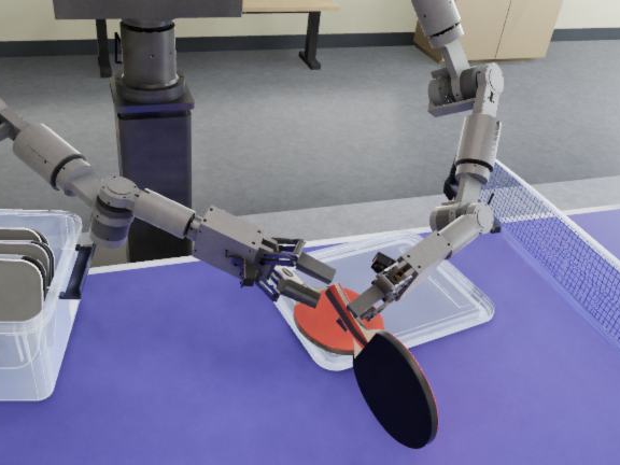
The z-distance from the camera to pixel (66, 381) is 38 inches.
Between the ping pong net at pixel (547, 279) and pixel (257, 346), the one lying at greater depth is the ping pong net at pixel (547, 279).
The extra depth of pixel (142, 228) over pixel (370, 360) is 16 inches.
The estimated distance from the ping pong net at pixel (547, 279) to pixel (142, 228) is 34 inches.
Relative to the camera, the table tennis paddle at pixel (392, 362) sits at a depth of 34 inches.
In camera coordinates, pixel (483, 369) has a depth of 43 inches.
